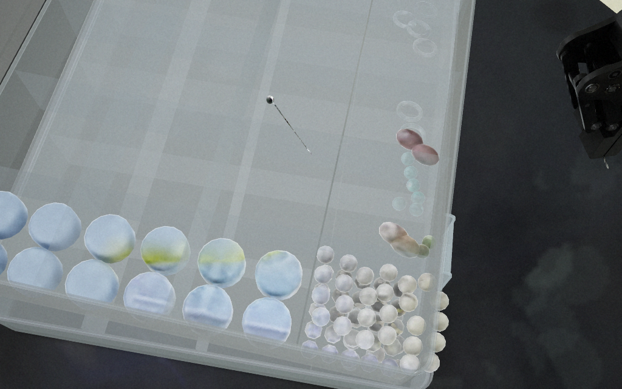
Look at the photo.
pixel [415, 144] depth (from camera) - 299mm
straight-line distance pixel [568, 84] to pixel [415, 144] - 77mm
depth reading for pixel [594, 112] - 268mm
pixel [568, 84] camera depth - 272mm
estimated 3D distance, pixel [133, 304] to pixel [261, 320] - 57mm
camera range to pixel [261, 320] - 255mm
3D dist pixel [594, 112] to pixel [347, 296] - 142mm
